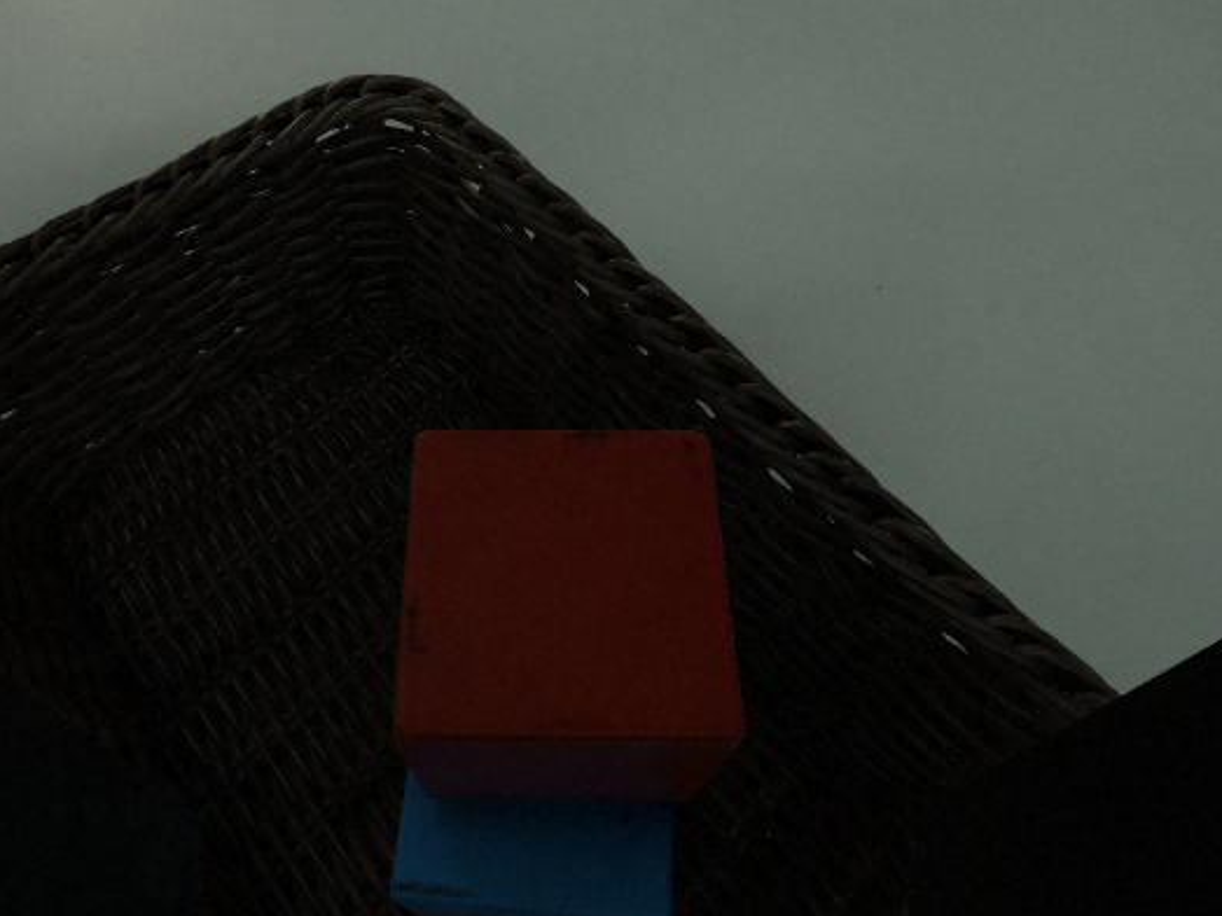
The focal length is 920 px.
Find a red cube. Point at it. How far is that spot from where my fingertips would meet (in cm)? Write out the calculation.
Where the fingertips would meet: at (558, 862), depth ≈ 9.7 cm
Red cube: at (566, 650), depth ≈ 13.6 cm
Forward = object depth − fingertip depth = 13.6 − 9.7 = 3.9 cm
Right of the fingertips ≈ 0.3 cm
Down from the fingertips ≈ -1.1 cm
Distance = √(forward² + right² + down²) = √(3.9² + 0.3² + (-1.1)²) = 4.1 cm
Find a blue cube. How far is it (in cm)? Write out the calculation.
Location: (550, 875)
Edges: (397, 841), (672, 875)
Apparent size = √((672 − 397)² + (875 − 841)²) = 277 px
Actual size ≈ 5.0 cm
Depth = focal length × actual size / apparent size = 920 × 5.0 / 277 = 16.6 cm
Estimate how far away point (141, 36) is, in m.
0.43
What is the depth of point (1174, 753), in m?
0.06
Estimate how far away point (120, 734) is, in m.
0.23
